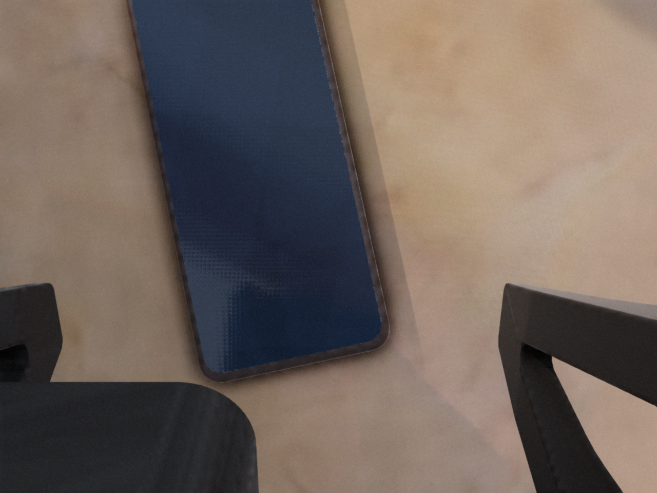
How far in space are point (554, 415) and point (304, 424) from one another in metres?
0.17

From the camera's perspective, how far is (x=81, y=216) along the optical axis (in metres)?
0.28

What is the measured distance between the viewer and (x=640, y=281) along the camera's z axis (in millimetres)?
273

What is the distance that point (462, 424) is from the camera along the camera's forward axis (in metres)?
0.27

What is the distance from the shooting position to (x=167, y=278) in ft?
0.91

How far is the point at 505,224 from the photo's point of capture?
27.5cm

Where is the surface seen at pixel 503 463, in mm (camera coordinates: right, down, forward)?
(71, 88, 270)

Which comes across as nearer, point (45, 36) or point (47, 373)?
point (47, 373)

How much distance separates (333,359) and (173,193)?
93mm

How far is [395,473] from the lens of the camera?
27.0 cm

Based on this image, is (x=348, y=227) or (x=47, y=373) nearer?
(x=47, y=373)

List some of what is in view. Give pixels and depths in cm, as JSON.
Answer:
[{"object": "smartphone", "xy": [253, 103], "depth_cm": 26.9}]

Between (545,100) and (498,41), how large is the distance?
0.105ft

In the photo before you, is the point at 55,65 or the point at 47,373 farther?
the point at 55,65

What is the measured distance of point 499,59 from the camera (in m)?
0.28

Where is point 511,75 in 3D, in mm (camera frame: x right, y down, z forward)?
(77, -72, 279)

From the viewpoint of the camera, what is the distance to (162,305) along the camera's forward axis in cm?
27.6

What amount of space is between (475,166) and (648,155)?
72 mm
